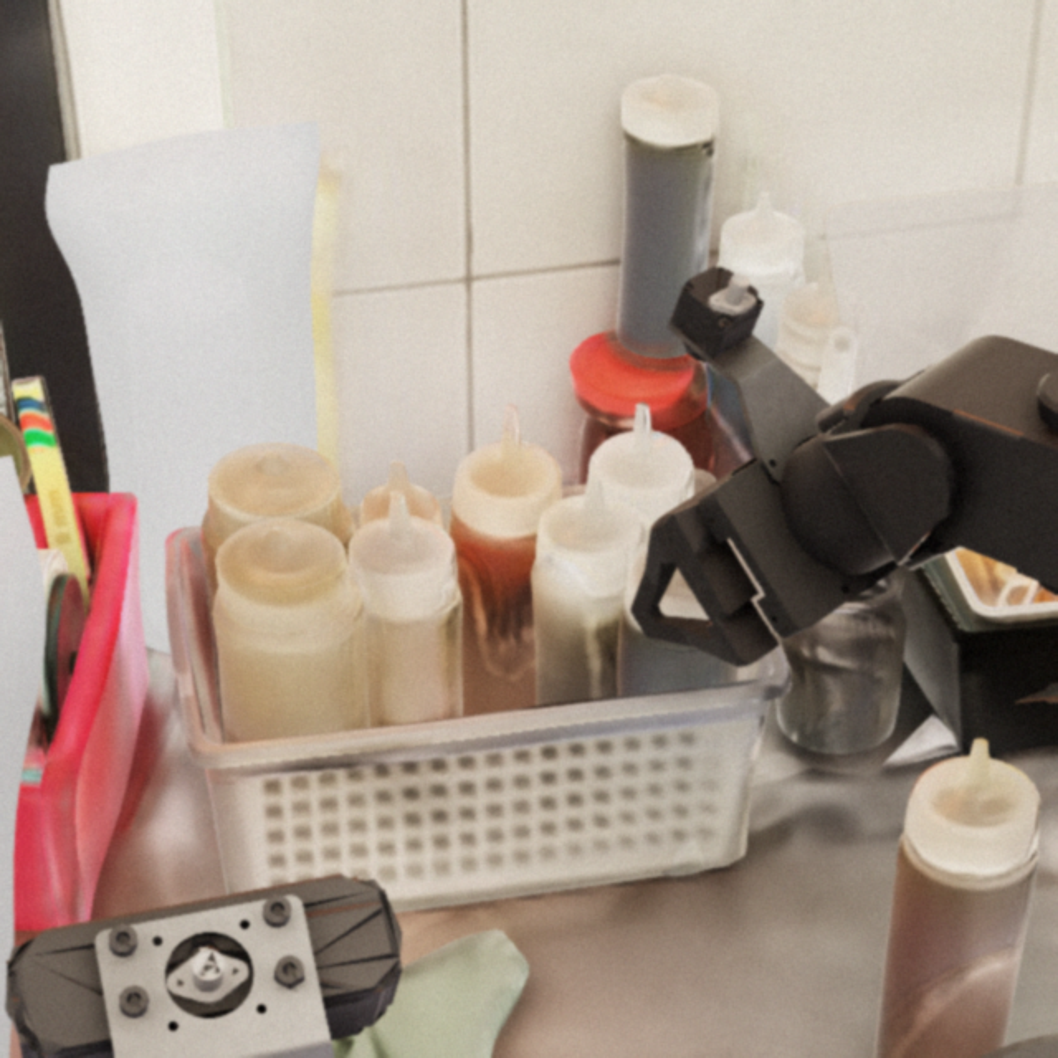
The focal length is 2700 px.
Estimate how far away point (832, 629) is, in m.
1.239
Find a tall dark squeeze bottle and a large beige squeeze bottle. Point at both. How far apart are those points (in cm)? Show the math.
Tall dark squeeze bottle: pixel (673, 220), depth: about 135.1 cm
Large beige squeeze bottle: pixel (262, 605), depth: about 111.4 cm
Difference in the image plane: about 26.1 cm
Depth difference = 135.1 - 111.4 = 23.7 cm
Distance = sqrt(difference in the image plane^2 + depth difference^2) = sqrt(26.1^2 + 23.7^2) = 35.3 cm
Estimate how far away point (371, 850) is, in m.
1.179
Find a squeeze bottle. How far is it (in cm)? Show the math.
Pixel: (972, 971)
Edges: (892, 893), (1029, 912)
Size in pixels = sqrt((1029 - 892)^2 + (912 - 893)^2) = 138 px
True size: about 5.3 cm
Depth = focal length * true size / size in pixels = 2700 * 5.3 / 138 = 103.7 cm
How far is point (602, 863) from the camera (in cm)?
121.1
